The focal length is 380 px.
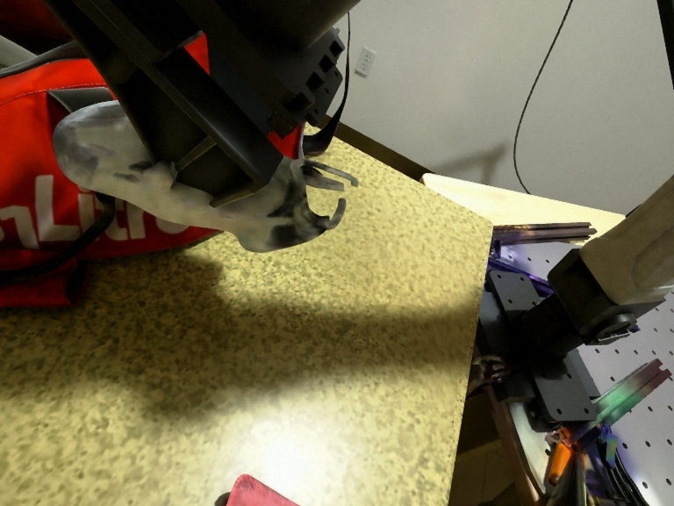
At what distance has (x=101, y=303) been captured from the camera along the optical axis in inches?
10.75

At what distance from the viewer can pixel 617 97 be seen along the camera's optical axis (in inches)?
58.20

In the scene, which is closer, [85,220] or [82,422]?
[82,422]

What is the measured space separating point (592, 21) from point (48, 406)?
1838mm

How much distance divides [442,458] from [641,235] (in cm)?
24.2

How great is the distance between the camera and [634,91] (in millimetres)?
1445

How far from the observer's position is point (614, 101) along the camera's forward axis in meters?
1.49

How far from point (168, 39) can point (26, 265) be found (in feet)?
0.72

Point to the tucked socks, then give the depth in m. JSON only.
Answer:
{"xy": [97, 142], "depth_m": 0.179}

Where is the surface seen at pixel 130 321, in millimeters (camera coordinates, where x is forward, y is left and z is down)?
(272, 150, 49)

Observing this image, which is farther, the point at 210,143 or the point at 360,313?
the point at 360,313

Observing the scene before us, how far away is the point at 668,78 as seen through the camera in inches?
54.47

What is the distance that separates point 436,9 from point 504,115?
1.738 ft

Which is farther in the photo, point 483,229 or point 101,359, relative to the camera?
point 483,229

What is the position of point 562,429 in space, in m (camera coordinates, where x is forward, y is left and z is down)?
(0.408, -0.245, 0.191)

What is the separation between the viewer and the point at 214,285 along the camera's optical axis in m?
0.31

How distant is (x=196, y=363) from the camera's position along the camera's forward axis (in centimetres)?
26.8

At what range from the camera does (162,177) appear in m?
0.17
